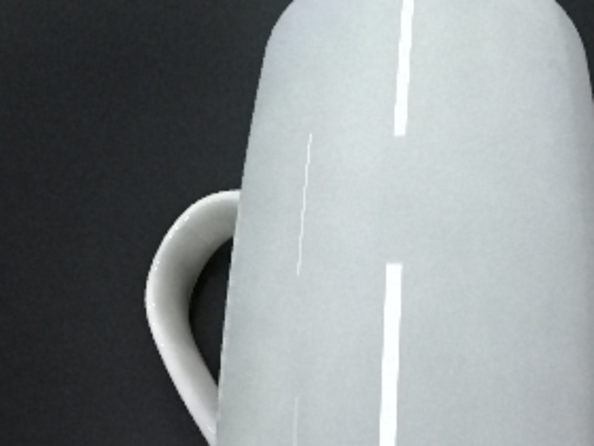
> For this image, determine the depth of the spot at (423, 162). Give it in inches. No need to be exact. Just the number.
4
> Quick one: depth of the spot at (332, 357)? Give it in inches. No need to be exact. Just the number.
4
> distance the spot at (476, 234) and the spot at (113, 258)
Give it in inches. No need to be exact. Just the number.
5
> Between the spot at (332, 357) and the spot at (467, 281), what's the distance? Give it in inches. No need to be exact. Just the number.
1
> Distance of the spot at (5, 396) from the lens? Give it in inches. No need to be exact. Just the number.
7
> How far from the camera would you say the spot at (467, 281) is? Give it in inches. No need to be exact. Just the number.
4
